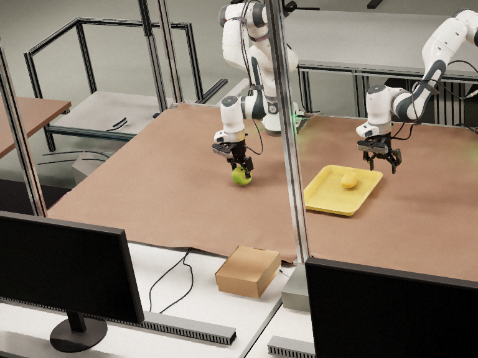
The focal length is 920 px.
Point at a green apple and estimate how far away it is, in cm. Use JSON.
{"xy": [238, 173], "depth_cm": 388.5}
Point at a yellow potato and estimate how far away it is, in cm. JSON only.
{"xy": [350, 183], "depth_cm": 373.9}
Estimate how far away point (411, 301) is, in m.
2.441
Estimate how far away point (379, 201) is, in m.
3.664
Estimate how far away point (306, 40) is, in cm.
532.2
